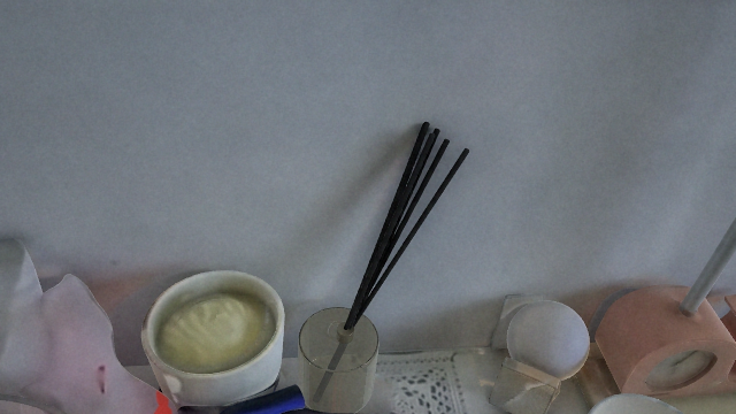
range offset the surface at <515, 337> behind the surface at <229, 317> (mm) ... 80
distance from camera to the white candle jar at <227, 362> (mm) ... 430
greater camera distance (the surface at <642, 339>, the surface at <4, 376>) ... surface at <642, 339>
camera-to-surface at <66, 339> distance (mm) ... 401
